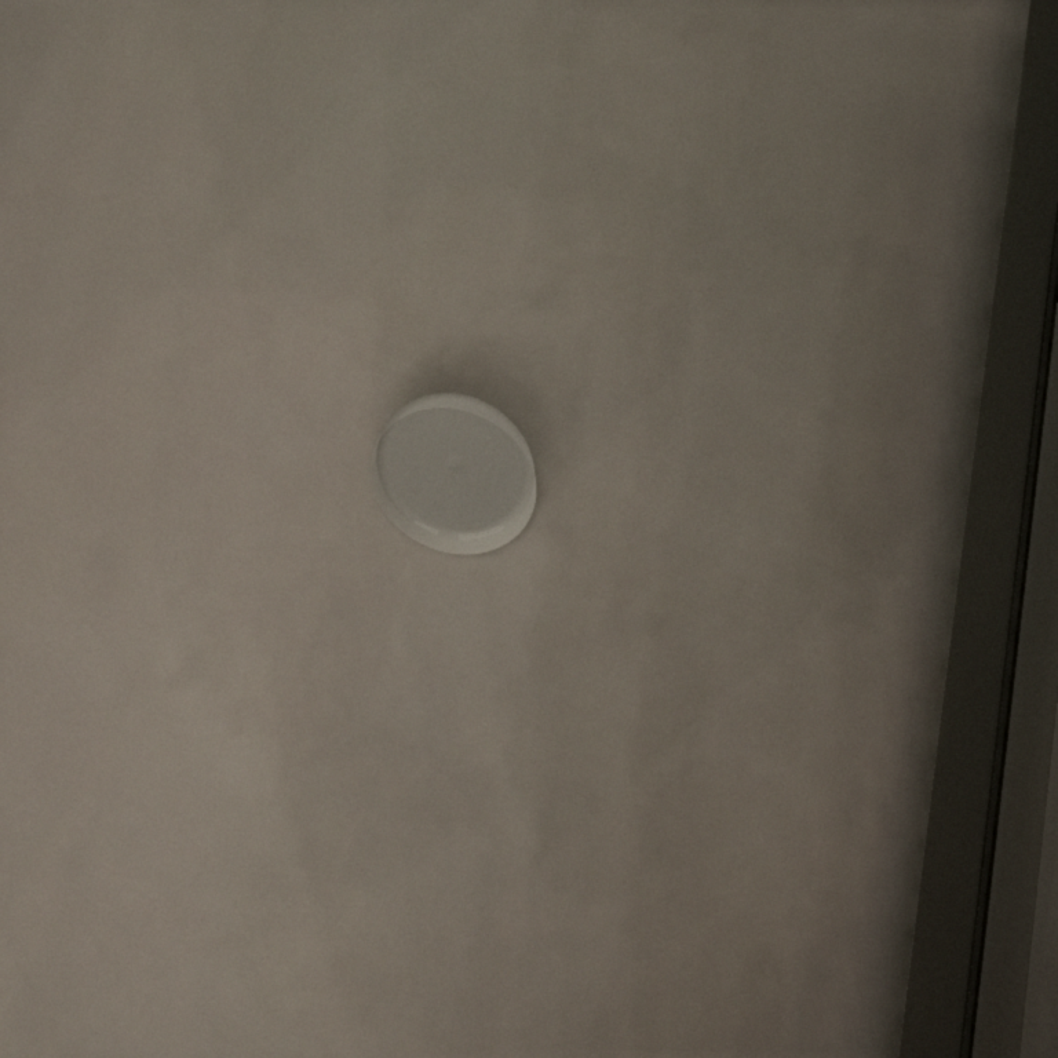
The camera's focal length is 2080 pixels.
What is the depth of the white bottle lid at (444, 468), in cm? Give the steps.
Physical span ≈ 2.9 cm
Edges: (380, 436), (532, 512)
Span in the image = √((532 − 380)² + (512 − 436)²) = 170 px
Depth = focal length × physical span ÷ span in the image = 2080 × 2.9 ÷ 170 = 35.5 cm
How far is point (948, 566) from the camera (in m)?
0.365
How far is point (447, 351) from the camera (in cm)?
37.0
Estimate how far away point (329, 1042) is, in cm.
33.1
